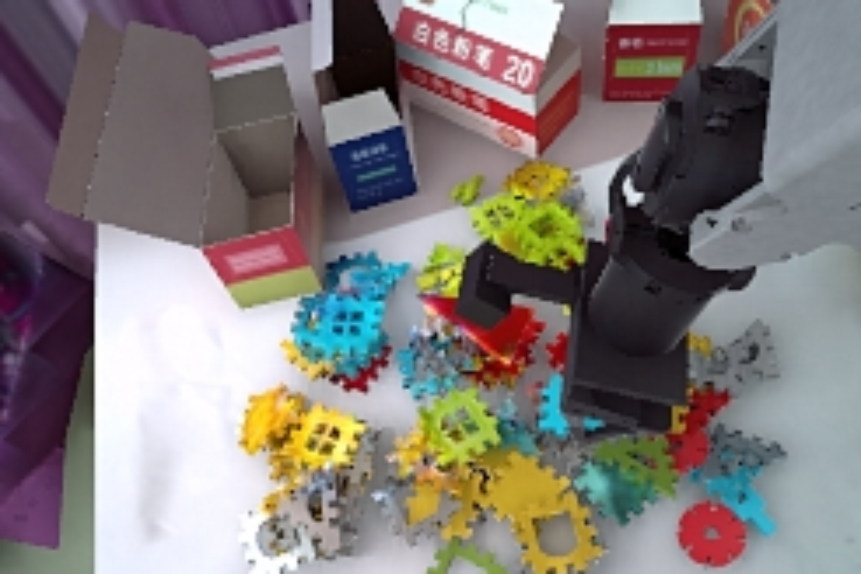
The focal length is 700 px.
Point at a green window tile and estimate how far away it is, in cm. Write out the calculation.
Position in the image: (460, 446)
Opposite edges: (428, 444), (489, 407)
Size in pixels = √((489 - 428)² + (444 - 407)²) = 71 px
Real size ≈ 5.2 cm
Depth = focal length × real size / size in pixels = 700 × 5.2 / 71 = 51.3 cm
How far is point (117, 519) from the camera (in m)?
0.53
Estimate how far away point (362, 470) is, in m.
0.51
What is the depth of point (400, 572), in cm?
48.8
